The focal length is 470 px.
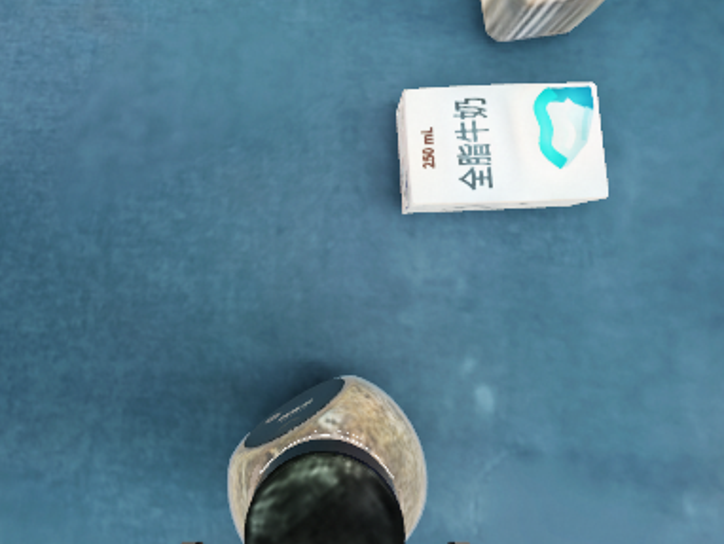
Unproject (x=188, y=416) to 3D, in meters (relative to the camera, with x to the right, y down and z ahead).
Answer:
(-0.104, 0.082, 0.288)

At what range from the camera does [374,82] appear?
0.287 metres

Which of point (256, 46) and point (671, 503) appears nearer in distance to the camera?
point (256, 46)

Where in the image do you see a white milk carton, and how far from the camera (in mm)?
(489, 154), 249 mm

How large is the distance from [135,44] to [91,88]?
0.128 ft

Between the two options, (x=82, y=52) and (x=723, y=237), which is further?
(x=723, y=237)

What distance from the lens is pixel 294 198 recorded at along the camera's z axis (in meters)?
0.287

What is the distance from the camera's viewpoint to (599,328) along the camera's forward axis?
29.9 cm

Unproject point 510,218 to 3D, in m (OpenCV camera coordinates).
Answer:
(0.090, -0.036, 0.294)

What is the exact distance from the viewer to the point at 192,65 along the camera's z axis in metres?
0.280

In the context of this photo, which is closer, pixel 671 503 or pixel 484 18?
pixel 484 18

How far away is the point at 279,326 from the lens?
0.289 m

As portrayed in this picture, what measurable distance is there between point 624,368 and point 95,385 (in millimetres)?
316

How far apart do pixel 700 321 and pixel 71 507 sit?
38.9cm

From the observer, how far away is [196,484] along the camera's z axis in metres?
0.289

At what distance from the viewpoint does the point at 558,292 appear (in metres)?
0.297

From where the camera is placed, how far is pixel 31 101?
0.905 feet

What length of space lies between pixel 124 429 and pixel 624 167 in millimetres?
342
